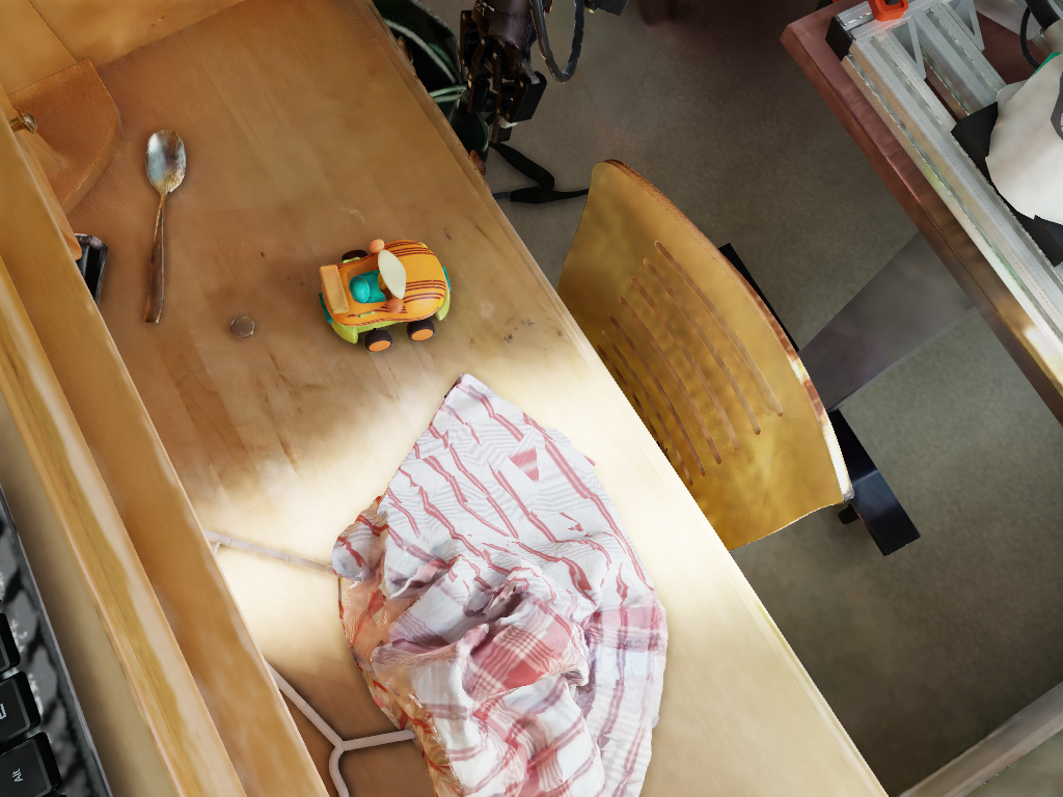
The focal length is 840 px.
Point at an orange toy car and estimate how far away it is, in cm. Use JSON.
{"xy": [409, 287], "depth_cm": 76.9}
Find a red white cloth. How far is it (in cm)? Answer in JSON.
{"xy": [510, 626], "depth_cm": 61.2}
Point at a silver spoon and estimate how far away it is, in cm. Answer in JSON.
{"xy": [166, 169], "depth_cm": 87.3}
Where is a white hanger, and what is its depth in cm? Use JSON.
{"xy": [333, 766], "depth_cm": 69.8}
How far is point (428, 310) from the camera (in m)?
0.780
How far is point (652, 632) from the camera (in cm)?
71.6
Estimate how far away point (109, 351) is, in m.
0.424
